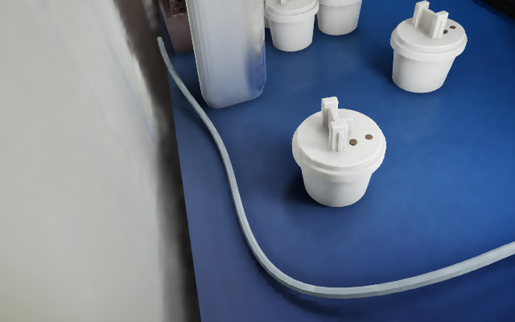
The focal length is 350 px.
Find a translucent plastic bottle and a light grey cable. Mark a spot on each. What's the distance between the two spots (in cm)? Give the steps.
Translucent plastic bottle: pixel (229, 29), depth ≈ 24.1 cm
Light grey cable: pixel (442, 273), depth ≈ 14.7 cm
Difference in the image plane ≈ 17.0 cm
Depth difference = 24.1 − 14.7 = 9.4 cm
Distance = √(difference in the image plane² + depth difference²) = √(17.0² + 9.4²) = 19.4 cm
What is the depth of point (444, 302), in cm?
16.3
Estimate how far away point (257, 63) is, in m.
0.26
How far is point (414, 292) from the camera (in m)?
0.17
